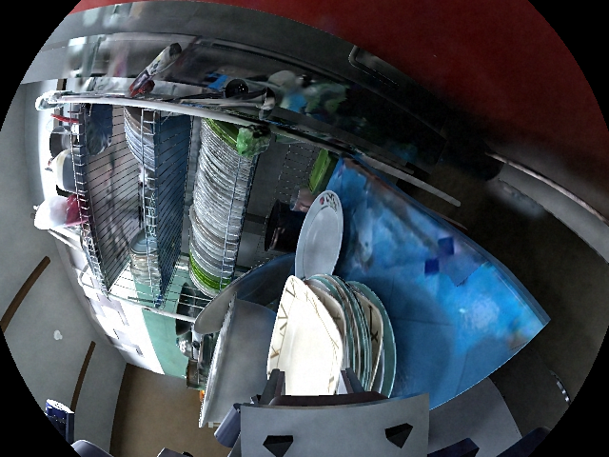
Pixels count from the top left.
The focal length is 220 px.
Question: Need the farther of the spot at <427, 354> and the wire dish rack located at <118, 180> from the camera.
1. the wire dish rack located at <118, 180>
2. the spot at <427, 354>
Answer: 1

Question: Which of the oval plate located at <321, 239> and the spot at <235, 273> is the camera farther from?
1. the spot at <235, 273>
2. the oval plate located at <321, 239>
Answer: 1

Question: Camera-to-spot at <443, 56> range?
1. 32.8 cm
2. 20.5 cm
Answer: 2

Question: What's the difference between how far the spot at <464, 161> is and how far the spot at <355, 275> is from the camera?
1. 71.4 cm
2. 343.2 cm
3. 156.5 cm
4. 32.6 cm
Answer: 4

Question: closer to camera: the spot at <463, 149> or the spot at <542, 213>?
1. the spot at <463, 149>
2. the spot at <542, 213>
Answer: 2

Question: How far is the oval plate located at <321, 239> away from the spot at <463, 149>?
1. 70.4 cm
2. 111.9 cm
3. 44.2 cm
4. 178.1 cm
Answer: 1

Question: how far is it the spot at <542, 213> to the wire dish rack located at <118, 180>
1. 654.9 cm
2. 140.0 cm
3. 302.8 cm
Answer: 2

